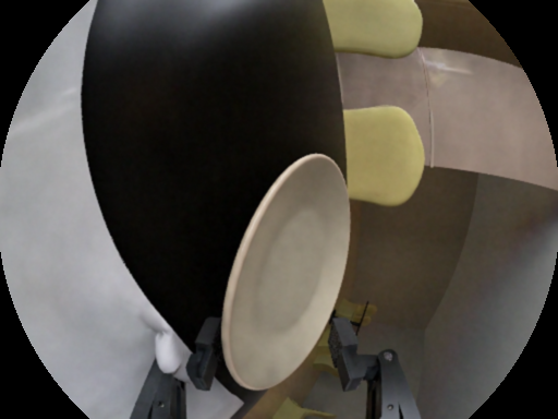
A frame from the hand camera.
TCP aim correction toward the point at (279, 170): Right: 0.001 m / up: 0.075 m.
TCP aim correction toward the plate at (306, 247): Right: 0.022 m / up: 0.019 m.
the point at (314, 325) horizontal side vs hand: Right.
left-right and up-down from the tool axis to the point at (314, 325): Right: 0.036 m / down: 0.070 m.
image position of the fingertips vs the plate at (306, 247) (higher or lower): Lower.
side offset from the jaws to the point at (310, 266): Right: 0.027 m.
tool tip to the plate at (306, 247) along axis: 0.072 m.
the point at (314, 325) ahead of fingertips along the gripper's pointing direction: 0.077 m.
